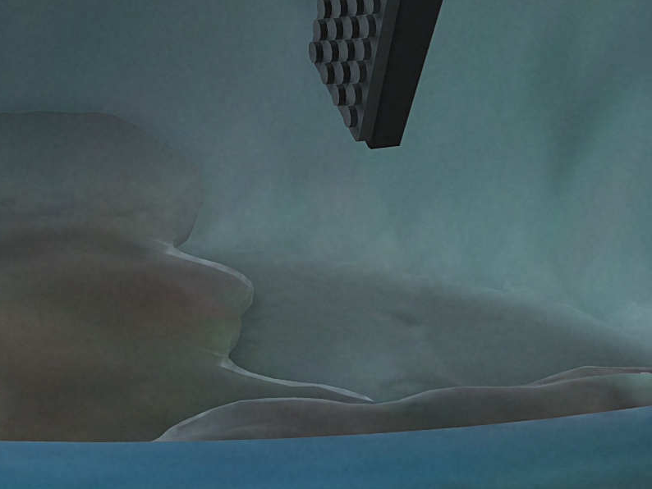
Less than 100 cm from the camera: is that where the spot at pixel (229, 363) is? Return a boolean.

True

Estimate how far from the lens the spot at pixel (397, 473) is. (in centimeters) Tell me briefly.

About 31.7 cm from the camera.

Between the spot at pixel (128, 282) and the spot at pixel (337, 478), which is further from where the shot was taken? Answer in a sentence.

The spot at pixel (128, 282) is further away.

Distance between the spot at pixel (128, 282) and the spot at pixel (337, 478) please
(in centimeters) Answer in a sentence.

My estimate is 25.3 cm.

